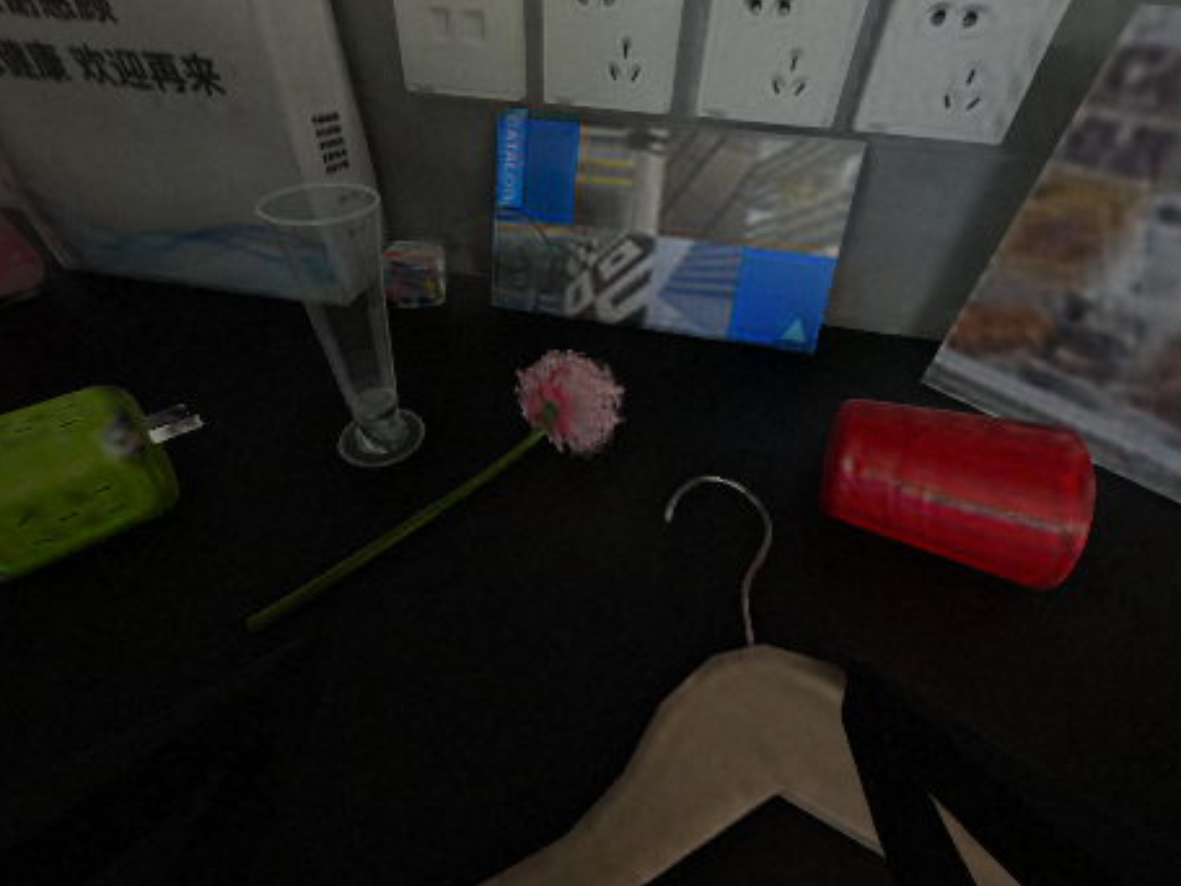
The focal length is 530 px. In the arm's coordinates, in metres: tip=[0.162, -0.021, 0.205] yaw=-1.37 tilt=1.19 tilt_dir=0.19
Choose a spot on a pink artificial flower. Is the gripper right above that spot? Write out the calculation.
Pink artificial flower: pixel (571, 384)
Going straight down, the gripper lands at: (570, 832)
Error right in the picture ≈ -0.009 m
Error up in the picture ≈ 0.179 m
Picture right, in the arm's axes = (cos(yaw), sin(yaw)) = (cos(-1.37), sin(-1.37)) = (0.199, -0.980)
Picture up, in the arm's axes = (-sin(yaw), cos(yaw)) = (0.980, 0.199)
Move = error right * picture right + error up * picture up = -0.009 * (0.199, -0.980) + 0.179 * (0.980, 0.199) = (0.174, 0.044) m
New position = tip + move = (0.162, -0.021) + (0.174, 0.044) = (0.336, 0.023) m
Distance to move = sqrt(0.174^2 + 0.044^2) = 0.179 m
Lined up (within 0.02 m)? 0.179 >= 0.02, so no
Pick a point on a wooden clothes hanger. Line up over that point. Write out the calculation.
Wooden clothes hanger: pixel (721, 762)
Going straight down, the gripper lands at: (570, 832)
Error right in the picture ≈ 0.050 m
Error up in the picture ≈ 0.019 m
Picture right, in the arm's axes = (cos(yaw), sin(yaw)) = (cos(-1.37), sin(-1.37)) = (0.199, -0.980)
Picture up, in the arm's axes = (-sin(yaw), cos(yaw)) = (0.980, 0.199)
Move = error right * picture right + error up * picture up = 0.050 * (0.199, -0.980) + 0.019 * (0.980, 0.199) = (0.029, -0.045) m
New position = tip + move = (0.162, -0.021) + (0.029, -0.045) = (0.191, -0.066) m
Distance to move = sqrt(0.029^2 + (-0.045)^2) = 0.054 m
Already lined up (within 0.02 m)? 0.054 >= 0.02, so no
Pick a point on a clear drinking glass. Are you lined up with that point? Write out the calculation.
Clear drinking glass: pixel (340, 275)
Going straight down, the gripper lands at: (570, 832)
Error right in the picture ≈ -0.108 m
Error up in the picture ≈ 0.157 m
Picture right, in the arm's axes = (cos(yaw), sin(yaw)) = (cos(-1.37), sin(-1.37)) = (0.199, -0.980)
Picture up, in the arm's axes = (-sin(yaw), cos(yaw)) = (0.980, 0.199)
Move = error right * picture right + error up * picture up = -0.108 * (0.199, -0.980) + 0.157 * (0.980, 0.199) = (0.132, 0.137) m
New position = tip + move = (0.162, -0.021) + (0.132, 0.137) = (0.294, 0.116) m
Distance to move = sqrt(0.132^2 + 0.137^2) = 0.190 m
Lined up (within 0.02 m)? 0.190 >= 0.02, so no
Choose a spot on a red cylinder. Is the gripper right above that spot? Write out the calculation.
Red cylinder: pixel (1034, 509)
Going straight down, the gripper lands at: (570, 832)
Error right in the picture ≈ 0.180 m
Error up in the picture ≈ 0.095 m
Picture right, in the arm's axes = (cos(yaw), sin(yaw)) = (cos(-1.37), sin(-1.37)) = (0.199, -0.980)
Picture up, in the arm's axes = (-sin(yaw), cos(yaw)) = (0.980, 0.199)
Move = error right * picture right + error up * picture up = 0.180 * (0.199, -0.980) + 0.095 * (0.980, 0.199) = (0.129, -0.157) m
New position = tip + move = (0.162, -0.021) + (0.129, -0.157) = (0.291, -0.178) m
Distance to move = sqrt(0.129^2 + (-0.157)^2) = 0.203 m
Lined up (within 0.02 m)? 0.203 >= 0.02, so no
